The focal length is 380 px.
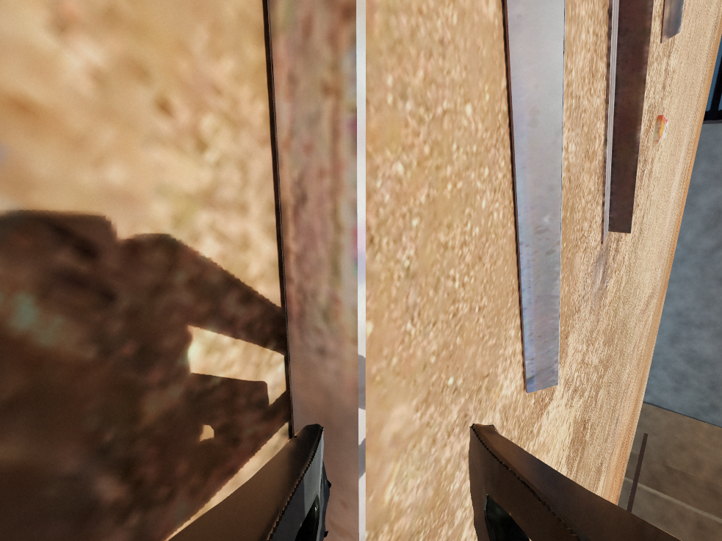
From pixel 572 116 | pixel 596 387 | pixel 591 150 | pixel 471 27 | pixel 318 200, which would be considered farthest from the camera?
pixel 596 387

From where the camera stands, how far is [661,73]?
56.3 cm

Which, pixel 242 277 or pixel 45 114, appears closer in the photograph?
pixel 45 114

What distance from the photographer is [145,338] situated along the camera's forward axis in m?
0.071

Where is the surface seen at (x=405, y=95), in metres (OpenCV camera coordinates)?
(0.013, -0.053, 0.115)

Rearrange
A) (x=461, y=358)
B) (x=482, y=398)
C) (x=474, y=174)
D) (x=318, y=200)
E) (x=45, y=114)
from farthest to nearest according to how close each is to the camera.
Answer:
(x=482, y=398) → (x=461, y=358) → (x=474, y=174) → (x=318, y=200) → (x=45, y=114)

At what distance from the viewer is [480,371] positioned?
205 mm

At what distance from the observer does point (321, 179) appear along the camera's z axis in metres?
0.076

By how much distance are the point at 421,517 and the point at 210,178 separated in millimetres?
180

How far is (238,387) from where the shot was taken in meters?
0.088

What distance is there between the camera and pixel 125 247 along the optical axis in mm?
65

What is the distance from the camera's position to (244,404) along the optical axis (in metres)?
0.090

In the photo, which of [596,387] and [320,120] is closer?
[320,120]

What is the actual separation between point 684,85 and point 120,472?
1313 mm

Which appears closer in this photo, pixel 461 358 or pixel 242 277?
pixel 242 277

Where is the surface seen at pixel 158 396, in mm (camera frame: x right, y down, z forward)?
(-39, 24, 74)

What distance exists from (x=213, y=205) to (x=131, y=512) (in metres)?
0.061

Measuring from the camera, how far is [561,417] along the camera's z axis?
16.72 inches

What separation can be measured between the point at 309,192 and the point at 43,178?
0.042 metres

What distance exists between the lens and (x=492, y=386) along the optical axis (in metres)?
0.225

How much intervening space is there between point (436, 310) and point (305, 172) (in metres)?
0.094

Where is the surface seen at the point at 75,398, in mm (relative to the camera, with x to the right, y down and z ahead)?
(-47, 21, 64)

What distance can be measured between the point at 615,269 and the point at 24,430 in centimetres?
64.8
